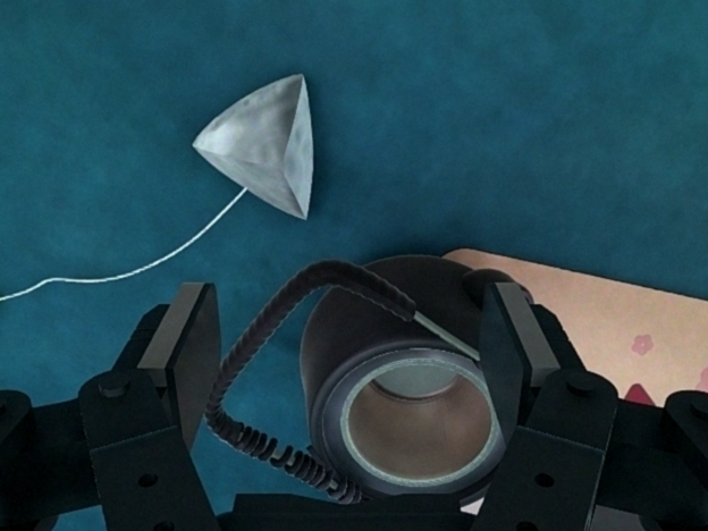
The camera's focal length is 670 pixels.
| the tea bag at (275, 143) rearward offset from the surface at (574, 355) | 0.105 m |
| distance from camera to the black teapot at (441, 292) | 0.247 m |
| sensor-to-surface at (381, 312) distance | 0.240 m |
| the surface at (237, 157) z-depth | 0.241 m |
| the container at (396, 404) distance from lens | 0.295 m |
